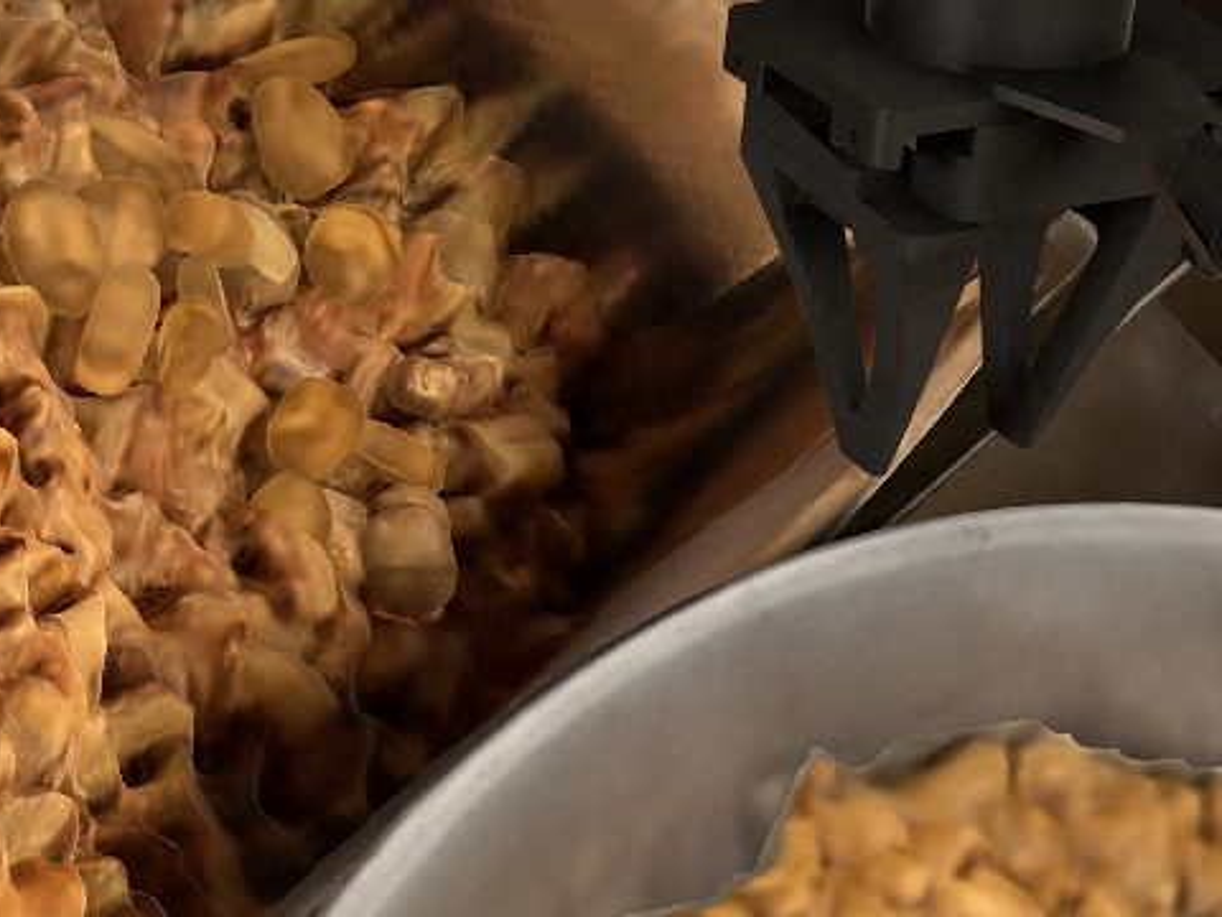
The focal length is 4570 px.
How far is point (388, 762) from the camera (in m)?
1.129
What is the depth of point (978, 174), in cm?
95.9
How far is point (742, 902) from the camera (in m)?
1.053
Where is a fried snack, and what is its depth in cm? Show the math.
Pixel: (439, 383)
Edges: (397, 376), (468, 400)
Size in pixels = √((468 - 397)² + (400 - 376)²) = 75 px
Real size ≈ 2.0 cm
Depth = focal length · real size / size in pixels = 4570 · 2.0 / 75 = 121.9 cm
